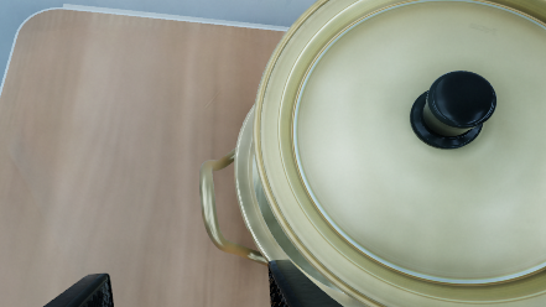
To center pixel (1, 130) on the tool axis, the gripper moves 159 mm to the left and 14 mm up.
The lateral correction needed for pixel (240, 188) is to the right.
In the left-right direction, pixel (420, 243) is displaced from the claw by 89 mm to the right.
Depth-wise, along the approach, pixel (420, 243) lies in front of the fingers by 49 mm.
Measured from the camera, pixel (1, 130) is 306 mm away.
